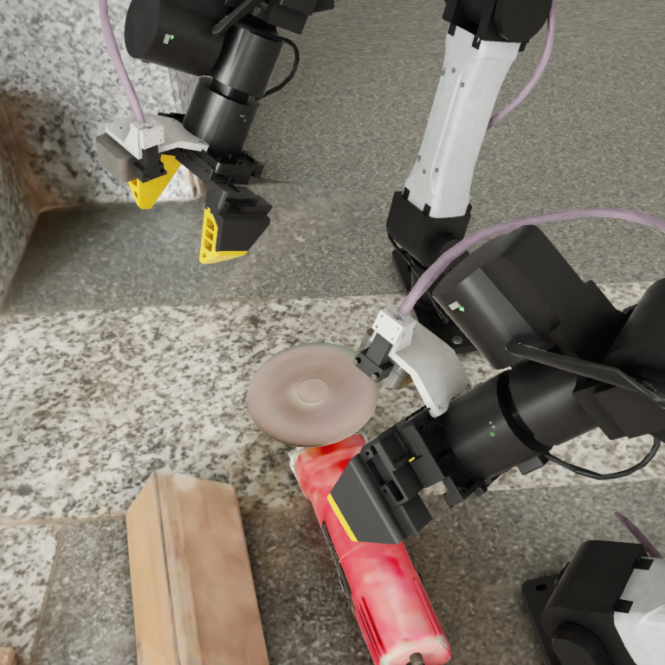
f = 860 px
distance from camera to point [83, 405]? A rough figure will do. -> 39 inches.
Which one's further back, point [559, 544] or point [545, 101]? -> Point [545, 101].
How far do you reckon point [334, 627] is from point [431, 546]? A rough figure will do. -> 5 inches.
